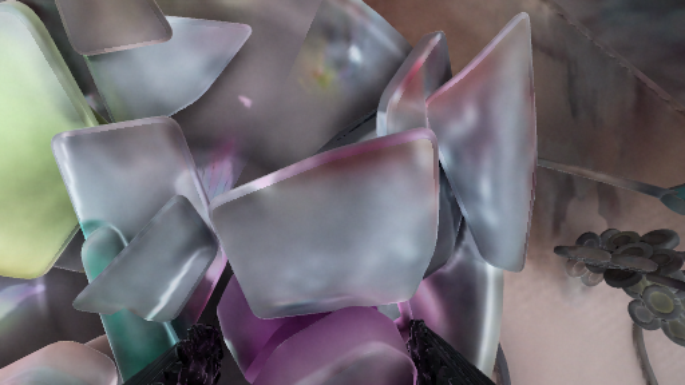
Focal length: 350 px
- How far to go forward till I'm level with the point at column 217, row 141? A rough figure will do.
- 5 centimeters
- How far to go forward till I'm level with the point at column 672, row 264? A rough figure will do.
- 2 centimeters
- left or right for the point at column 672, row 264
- right
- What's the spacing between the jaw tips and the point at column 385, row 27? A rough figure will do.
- 8 centimeters
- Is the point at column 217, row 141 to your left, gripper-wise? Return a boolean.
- true
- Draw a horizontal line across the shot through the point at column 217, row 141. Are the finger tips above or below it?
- below
